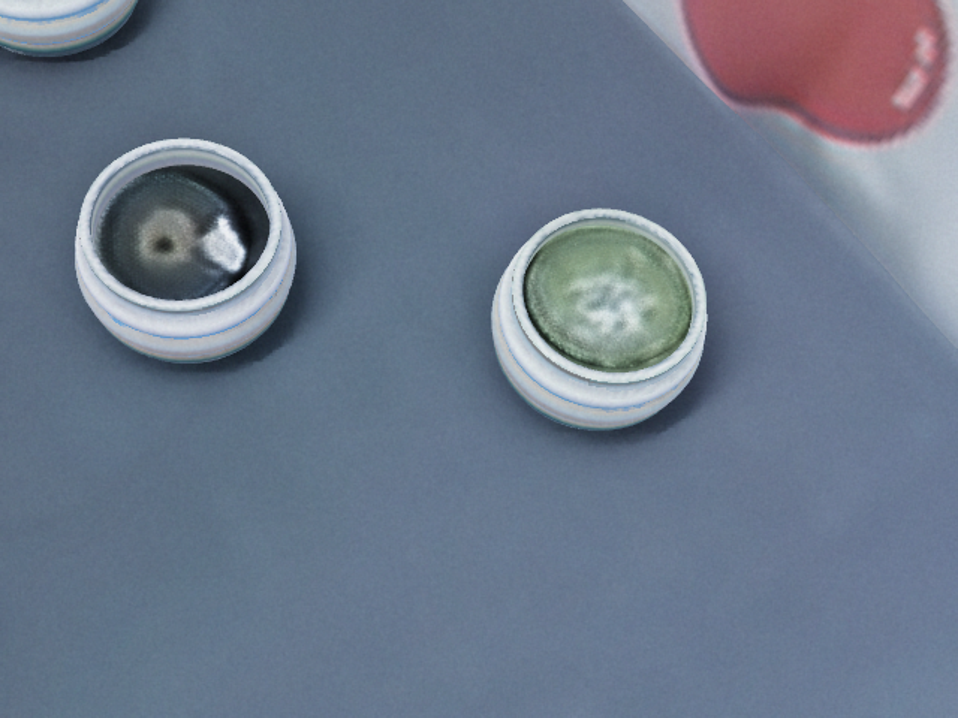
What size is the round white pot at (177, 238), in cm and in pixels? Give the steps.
Physical size ≈ 6.6 cm
Opposite edges: (185, 139), (185, 363)
Size in the image = 363 - 139 = 224 px
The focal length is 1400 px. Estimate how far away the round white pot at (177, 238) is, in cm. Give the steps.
Distance = focal length * physical size / size in the image = 1400 * 6.6 / 224 = 41.2 cm
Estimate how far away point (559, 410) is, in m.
0.407
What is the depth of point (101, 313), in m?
0.403
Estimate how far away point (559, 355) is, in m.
0.394
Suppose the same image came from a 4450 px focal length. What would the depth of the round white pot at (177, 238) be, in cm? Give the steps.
Distance = focal length * physical size / size in the image = 4450 * 6.6 / 224 = 131.1 cm
